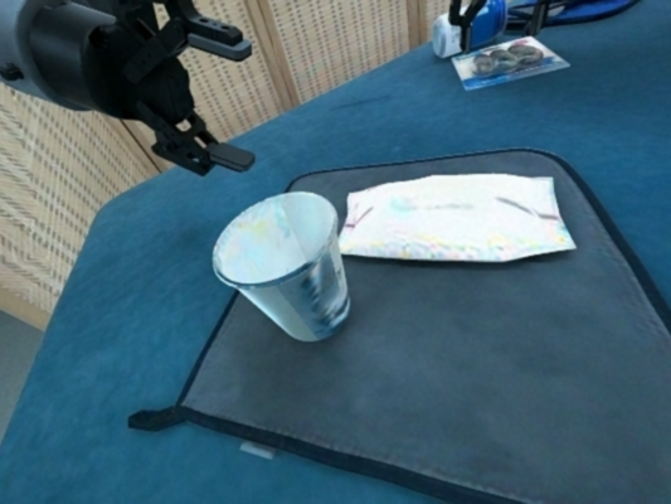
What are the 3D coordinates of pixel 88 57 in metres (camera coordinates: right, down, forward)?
(-0.182, -0.143, 0.188)

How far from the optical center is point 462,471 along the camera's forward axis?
139mm

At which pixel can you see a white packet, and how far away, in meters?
(402, 222), 0.237 meters

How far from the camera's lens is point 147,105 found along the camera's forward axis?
0.713 ft

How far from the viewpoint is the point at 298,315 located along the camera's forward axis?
170 millimetres

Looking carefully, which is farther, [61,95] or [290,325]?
[61,95]

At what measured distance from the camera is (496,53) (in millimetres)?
456

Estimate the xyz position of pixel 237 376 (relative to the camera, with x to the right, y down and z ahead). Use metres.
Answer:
(-0.074, 0.092, 0.199)

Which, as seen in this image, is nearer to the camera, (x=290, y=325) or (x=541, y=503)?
(x=541, y=503)

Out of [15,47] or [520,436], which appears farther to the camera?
[15,47]

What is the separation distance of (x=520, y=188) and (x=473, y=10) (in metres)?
0.36

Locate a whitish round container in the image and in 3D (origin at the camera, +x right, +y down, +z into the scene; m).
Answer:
(282, 238), at (-0.043, -0.010, 0.212)

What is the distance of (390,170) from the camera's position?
33.1 centimetres

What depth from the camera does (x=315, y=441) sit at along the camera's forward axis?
16.1 centimetres

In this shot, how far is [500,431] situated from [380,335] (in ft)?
0.26

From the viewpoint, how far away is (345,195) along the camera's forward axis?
0.32 metres

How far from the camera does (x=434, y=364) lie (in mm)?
175

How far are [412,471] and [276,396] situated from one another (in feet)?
0.29

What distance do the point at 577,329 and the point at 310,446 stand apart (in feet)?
0.56
